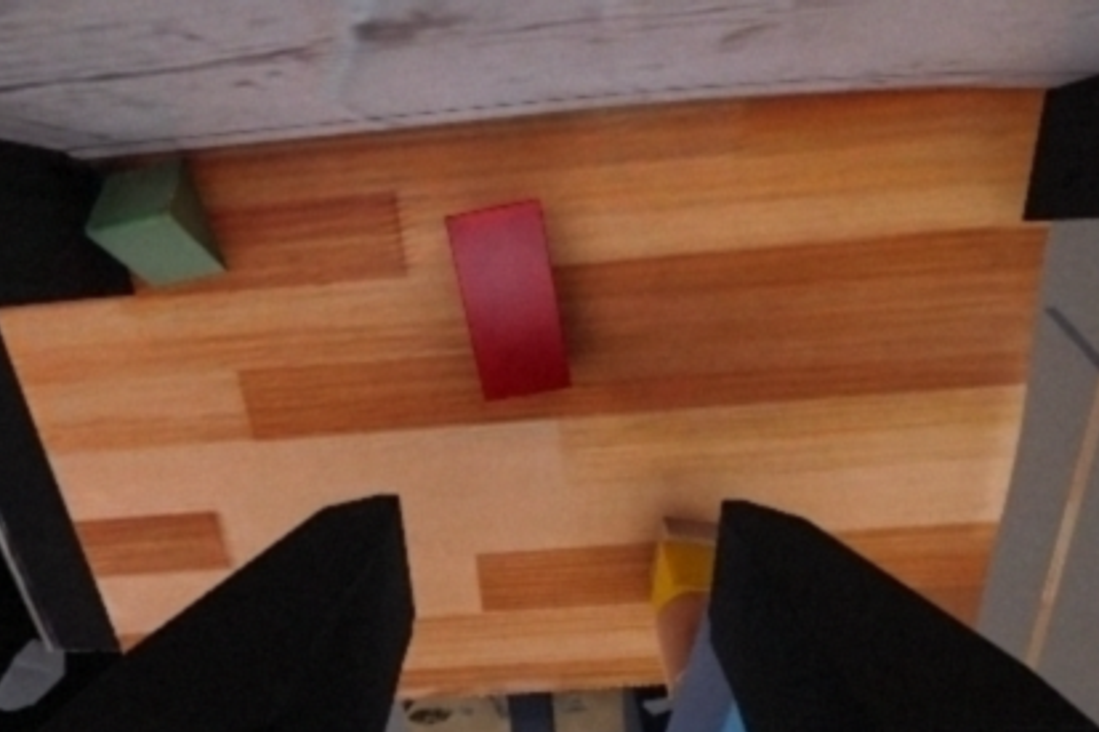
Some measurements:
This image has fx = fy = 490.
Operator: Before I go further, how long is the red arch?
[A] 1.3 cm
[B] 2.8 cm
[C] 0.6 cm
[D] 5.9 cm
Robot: D
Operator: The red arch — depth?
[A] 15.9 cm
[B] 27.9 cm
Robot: A
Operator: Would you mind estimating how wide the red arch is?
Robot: 2.9 cm
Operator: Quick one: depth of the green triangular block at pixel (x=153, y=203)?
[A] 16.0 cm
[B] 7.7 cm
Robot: A
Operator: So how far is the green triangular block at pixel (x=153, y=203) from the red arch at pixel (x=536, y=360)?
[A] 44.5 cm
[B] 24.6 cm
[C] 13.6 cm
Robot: C
